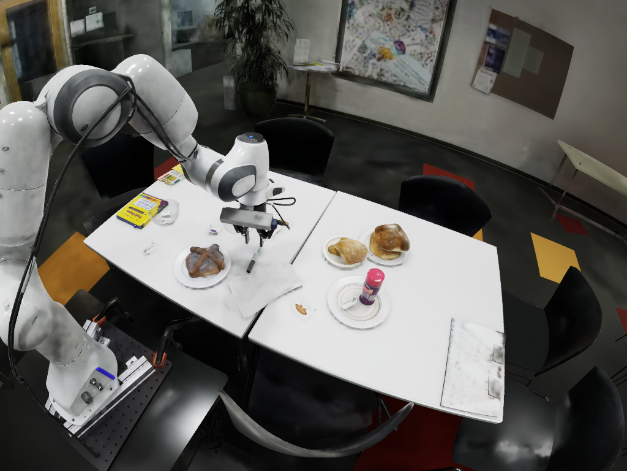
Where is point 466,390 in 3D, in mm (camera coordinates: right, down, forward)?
(416, 421, 684)

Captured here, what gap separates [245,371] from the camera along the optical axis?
1374mm

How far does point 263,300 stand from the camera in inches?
33.76

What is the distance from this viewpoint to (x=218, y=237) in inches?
40.65

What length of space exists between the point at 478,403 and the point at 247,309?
2.305 ft

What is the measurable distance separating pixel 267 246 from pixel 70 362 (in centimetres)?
70.7

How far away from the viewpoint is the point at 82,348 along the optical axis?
1.534 feet

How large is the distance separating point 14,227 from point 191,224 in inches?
31.32

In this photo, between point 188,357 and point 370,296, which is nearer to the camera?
point 188,357

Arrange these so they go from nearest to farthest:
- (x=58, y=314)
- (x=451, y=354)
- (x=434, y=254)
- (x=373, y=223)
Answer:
(x=58, y=314) → (x=451, y=354) → (x=434, y=254) → (x=373, y=223)

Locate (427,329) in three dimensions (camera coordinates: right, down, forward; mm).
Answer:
(340, 279, 833)

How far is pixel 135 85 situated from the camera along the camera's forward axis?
13.90 inches

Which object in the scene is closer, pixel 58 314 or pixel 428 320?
pixel 58 314

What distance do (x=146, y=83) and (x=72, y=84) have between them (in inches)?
5.15

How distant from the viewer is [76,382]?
1.483ft

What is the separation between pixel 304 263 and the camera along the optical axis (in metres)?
0.98

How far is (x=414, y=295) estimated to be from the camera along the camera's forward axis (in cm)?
92.4
